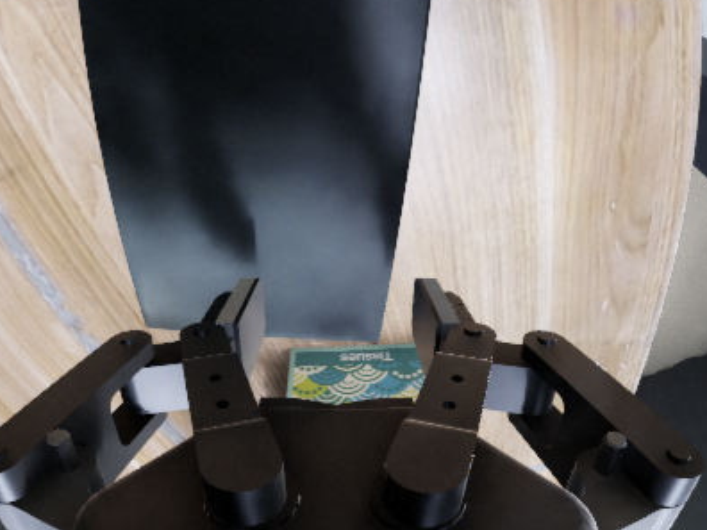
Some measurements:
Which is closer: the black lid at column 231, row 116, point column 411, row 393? black lid at column 231, row 116
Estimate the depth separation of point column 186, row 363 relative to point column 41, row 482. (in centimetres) 2.3
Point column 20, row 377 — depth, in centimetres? 37.1
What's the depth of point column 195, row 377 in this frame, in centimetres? 8.4
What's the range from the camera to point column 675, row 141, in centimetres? 23.7
